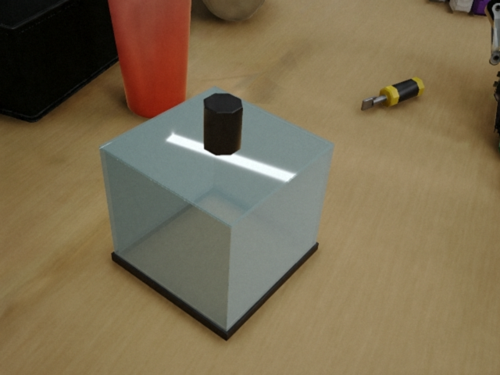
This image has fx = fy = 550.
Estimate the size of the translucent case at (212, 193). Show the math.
Real span: about 15.3 cm
Edges: (125, 132), (306, 260)
Apparent span = sqrt((306 - 125)^2 + (260 - 132)^2) = 222 px
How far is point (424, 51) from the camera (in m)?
0.705
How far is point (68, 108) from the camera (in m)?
0.515
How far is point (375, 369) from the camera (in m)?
0.337
